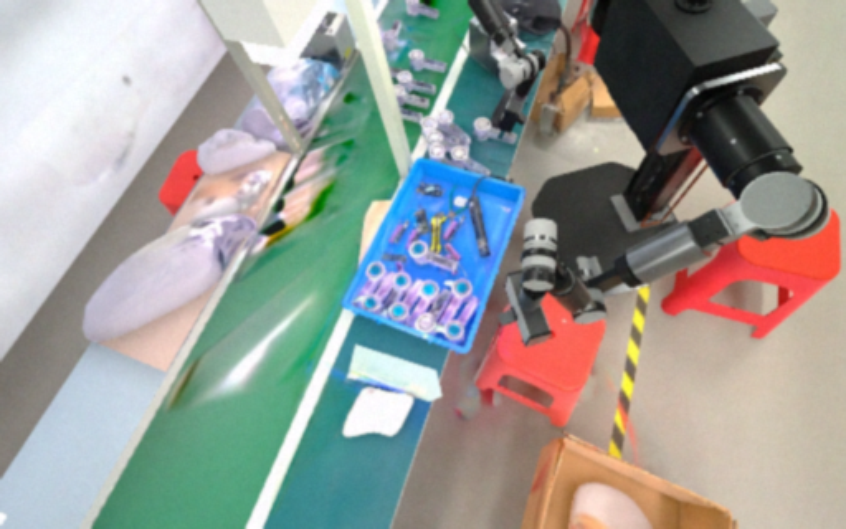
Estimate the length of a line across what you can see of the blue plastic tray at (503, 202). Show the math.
True span ≈ 37.6 cm
Opposite edges: (380, 227), (497, 273)
Span in the image = √((497 − 380)² + (273 − 227)²) = 126 px
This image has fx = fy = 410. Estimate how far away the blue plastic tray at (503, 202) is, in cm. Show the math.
Depth = focal length × true span ÷ span in the image = 410 × 37.6 ÷ 126 = 122.3 cm
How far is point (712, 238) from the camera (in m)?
0.752
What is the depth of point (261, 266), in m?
1.333
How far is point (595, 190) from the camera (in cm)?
171.6
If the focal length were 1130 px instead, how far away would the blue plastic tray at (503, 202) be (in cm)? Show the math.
Depth = focal length × true span ÷ span in the image = 1130 × 37.6 ÷ 126 = 337.2 cm
